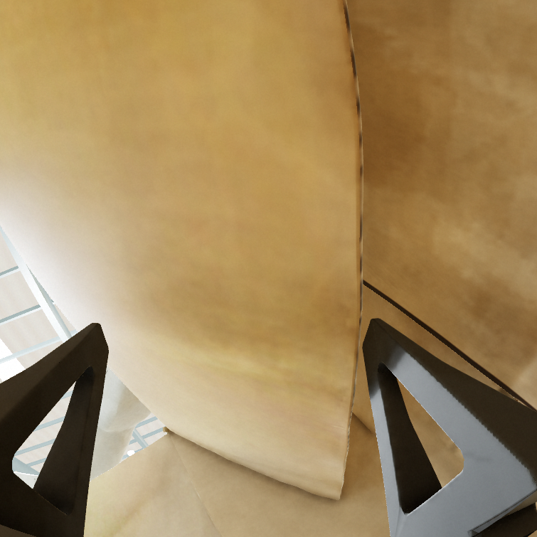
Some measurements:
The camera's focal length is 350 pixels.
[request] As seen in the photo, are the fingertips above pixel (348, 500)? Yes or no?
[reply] Yes.
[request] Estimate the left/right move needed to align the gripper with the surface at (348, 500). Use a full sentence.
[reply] The left/right gap between the gripper fingers and the surface at (348, 500) measures 9.3 centimetres right.
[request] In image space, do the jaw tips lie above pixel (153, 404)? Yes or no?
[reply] Yes.
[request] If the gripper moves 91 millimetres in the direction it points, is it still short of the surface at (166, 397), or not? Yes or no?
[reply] no
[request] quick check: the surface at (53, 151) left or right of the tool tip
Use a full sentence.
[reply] To center on the surface at (53, 151), the arm must translate left.
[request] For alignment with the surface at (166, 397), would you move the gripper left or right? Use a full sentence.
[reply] To line up with the surface at (166, 397), the gripper must shift left.
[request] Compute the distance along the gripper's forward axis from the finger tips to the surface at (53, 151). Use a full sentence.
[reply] The forward offset of the surface at (53, 151) from the gripper's fingertips along the tool axis is 1.5 centimetres.
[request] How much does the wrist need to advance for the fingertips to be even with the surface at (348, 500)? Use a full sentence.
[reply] Only counting the approach direction, the surface at (348, 500) is forward of the fingertip plane by 0.6 centimetres.
